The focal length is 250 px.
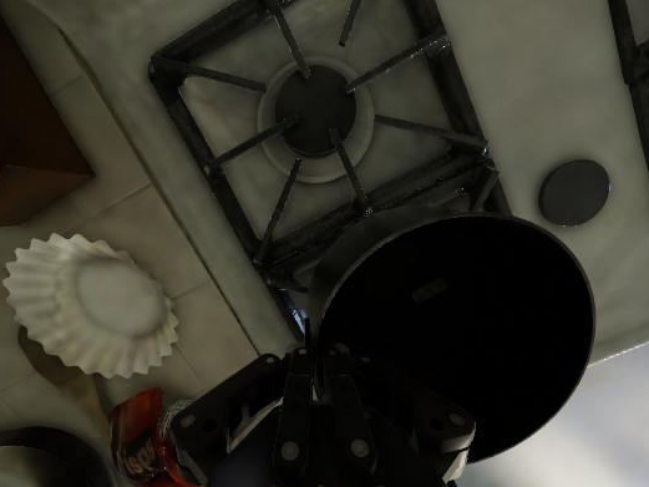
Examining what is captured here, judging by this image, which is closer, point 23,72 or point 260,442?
point 260,442

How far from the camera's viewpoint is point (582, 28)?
26.4 cm

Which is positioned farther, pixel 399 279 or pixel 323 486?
pixel 399 279

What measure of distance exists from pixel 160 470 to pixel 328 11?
0.486m

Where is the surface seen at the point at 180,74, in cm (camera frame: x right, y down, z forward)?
(-13.2, -15.1, 22.7)

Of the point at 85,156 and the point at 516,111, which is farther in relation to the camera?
the point at 516,111

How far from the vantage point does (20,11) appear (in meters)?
0.212

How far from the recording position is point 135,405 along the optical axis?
9.50 inches

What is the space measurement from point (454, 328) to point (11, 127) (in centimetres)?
40.5

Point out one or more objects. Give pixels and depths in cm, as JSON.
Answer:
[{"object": "stove grate", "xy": [208, 33], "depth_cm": 23.6}, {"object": "white fluted container", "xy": [130, 313], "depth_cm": 25.6}, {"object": "burner cap", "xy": [579, 201], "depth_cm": 28.1}]

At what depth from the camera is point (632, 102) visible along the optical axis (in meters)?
0.279

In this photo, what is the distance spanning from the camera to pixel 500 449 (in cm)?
18.6

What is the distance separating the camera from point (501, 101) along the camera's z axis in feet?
0.878

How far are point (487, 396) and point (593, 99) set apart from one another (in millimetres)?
298

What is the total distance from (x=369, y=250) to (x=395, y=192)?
0.473ft

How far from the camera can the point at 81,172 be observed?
0.717 ft

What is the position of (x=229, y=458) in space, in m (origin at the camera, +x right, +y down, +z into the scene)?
(-0.035, 0.080, 0.085)

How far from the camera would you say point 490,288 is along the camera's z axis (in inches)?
9.72
